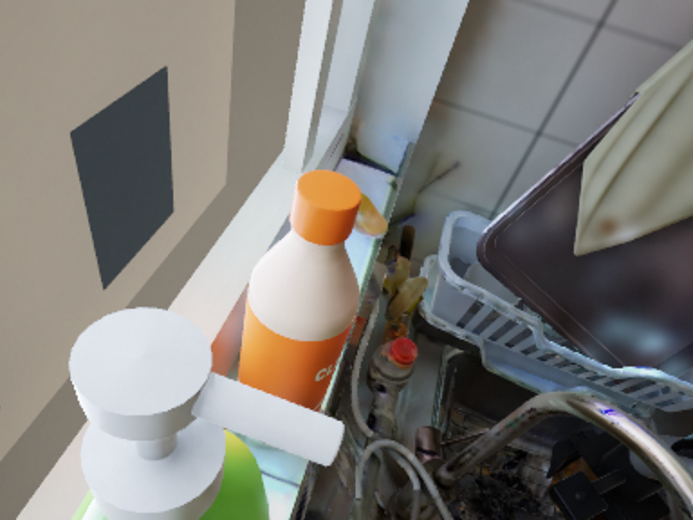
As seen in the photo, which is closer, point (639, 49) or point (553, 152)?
point (639, 49)

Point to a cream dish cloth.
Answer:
(641, 188)

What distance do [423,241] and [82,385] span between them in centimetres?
75.3

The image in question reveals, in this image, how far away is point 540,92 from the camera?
611mm

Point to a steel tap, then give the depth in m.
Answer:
(432, 441), 0.568 m

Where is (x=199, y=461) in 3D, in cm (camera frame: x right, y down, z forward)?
(-3.4, 4.7, 11.3)

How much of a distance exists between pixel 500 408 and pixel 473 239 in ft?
1.051

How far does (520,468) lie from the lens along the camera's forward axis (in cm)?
88.6

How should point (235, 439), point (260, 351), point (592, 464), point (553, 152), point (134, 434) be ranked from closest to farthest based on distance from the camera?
point (134, 434) → point (235, 439) → point (260, 351) → point (592, 464) → point (553, 152)

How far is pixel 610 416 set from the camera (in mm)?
312

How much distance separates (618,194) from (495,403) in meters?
0.453

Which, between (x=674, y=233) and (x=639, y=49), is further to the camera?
(x=674, y=233)

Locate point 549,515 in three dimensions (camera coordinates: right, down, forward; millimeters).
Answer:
(345, 435, 834)

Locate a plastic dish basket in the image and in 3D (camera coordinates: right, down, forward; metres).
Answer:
(459,242), at (0.176, -0.027, 0.764)

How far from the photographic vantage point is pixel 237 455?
0.159 meters

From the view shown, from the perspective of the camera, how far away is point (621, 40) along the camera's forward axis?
0.553m

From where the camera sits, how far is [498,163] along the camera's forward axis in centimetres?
68.7

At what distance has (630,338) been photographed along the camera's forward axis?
2.217 ft

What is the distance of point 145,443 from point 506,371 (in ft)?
2.348

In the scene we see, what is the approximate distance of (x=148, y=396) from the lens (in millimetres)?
83
